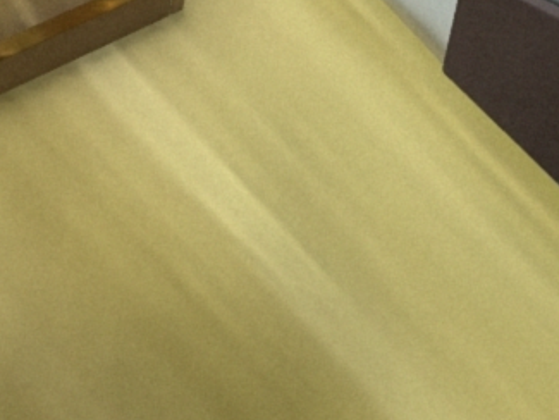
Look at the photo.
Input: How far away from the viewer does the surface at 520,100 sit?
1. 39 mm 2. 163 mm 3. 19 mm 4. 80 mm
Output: 4.
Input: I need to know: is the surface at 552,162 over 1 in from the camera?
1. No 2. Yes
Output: 2.
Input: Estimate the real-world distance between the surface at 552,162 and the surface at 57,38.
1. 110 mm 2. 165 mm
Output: 2.
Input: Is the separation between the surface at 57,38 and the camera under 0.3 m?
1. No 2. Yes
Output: 2.
